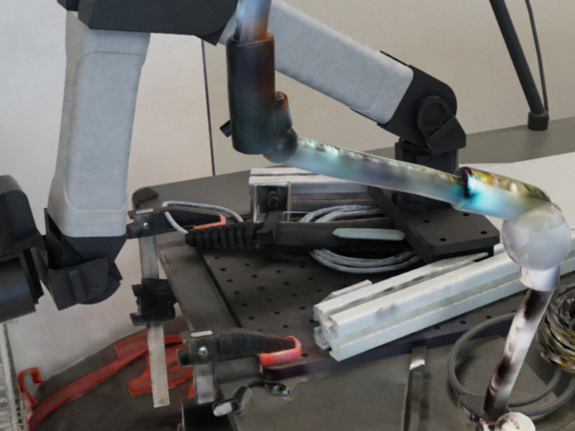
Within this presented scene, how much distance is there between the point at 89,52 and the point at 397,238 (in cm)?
37.7

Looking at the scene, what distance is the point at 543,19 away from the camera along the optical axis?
7.002 feet

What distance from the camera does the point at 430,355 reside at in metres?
0.976

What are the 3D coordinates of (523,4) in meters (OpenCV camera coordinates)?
(0.447, -0.400, 2.107)

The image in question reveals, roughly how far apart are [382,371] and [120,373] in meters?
1.119

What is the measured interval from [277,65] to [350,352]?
0.839 feet

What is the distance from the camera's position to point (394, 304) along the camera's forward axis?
958mm

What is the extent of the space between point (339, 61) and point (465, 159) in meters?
0.437

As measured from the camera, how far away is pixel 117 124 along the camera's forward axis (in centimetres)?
89.0

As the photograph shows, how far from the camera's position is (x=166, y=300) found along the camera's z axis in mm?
1203

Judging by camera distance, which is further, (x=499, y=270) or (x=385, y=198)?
(x=385, y=198)

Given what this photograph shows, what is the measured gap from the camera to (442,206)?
1.074m

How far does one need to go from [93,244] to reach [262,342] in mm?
170

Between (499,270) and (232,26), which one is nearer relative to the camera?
(232,26)

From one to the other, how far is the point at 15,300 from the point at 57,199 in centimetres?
9.2

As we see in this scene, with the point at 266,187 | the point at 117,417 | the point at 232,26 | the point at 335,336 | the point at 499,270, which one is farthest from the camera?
the point at 117,417

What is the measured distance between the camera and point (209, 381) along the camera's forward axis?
0.953 meters

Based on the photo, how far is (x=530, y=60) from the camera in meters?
2.164

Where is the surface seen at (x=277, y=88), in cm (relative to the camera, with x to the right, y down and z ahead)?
(-1.9, -23.5, 202.0)

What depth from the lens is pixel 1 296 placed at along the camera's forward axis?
0.897 metres

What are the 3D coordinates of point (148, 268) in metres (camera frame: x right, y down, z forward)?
(-0.152, 0.058, 1.187)

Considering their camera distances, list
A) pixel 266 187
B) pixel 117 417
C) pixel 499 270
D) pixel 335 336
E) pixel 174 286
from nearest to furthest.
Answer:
pixel 335 336 → pixel 499 270 → pixel 174 286 → pixel 266 187 → pixel 117 417

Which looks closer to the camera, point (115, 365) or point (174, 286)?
point (174, 286)
